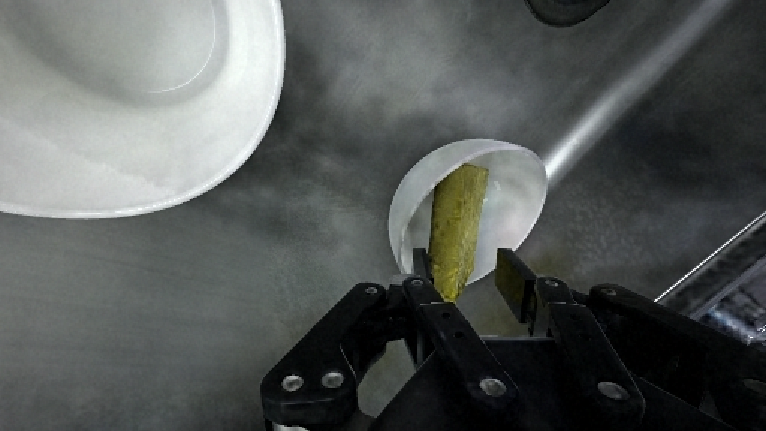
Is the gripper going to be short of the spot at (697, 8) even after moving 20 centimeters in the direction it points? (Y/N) N
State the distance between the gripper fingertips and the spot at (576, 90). 18.2 centimeters
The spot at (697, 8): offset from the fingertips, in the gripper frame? right: 18.7 centimeters / up: 15.7 centimeters / forward: 11.6 centimeters
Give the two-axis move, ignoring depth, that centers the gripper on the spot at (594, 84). right: 12.1 centimeters / up: 10.4 centimeters
